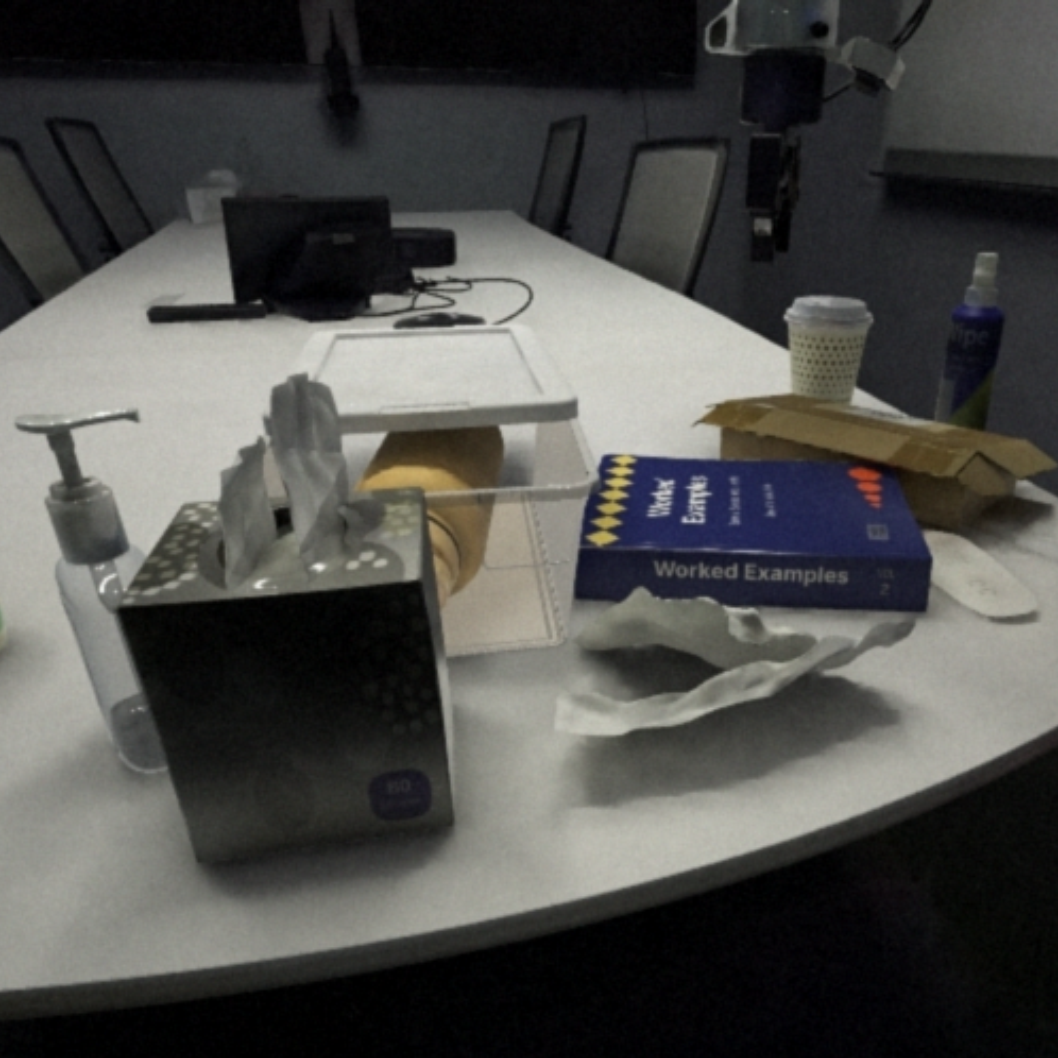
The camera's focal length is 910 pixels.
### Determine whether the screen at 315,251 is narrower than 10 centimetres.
no

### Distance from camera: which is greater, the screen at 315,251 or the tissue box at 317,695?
the screen

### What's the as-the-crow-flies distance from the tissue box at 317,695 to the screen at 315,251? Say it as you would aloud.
one hundred thirty-three centimetres

